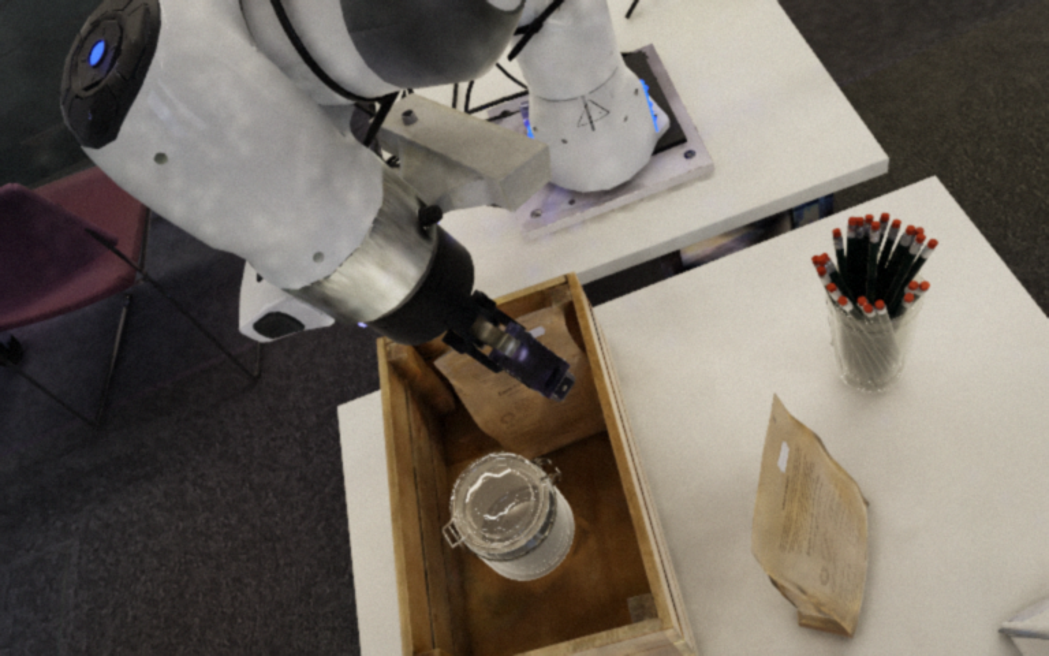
Looking at the clear glass jar at (522,525), how wide is it?
127 mm
Depth estimate for the clear glass jar at (522,525), please.
717 mm
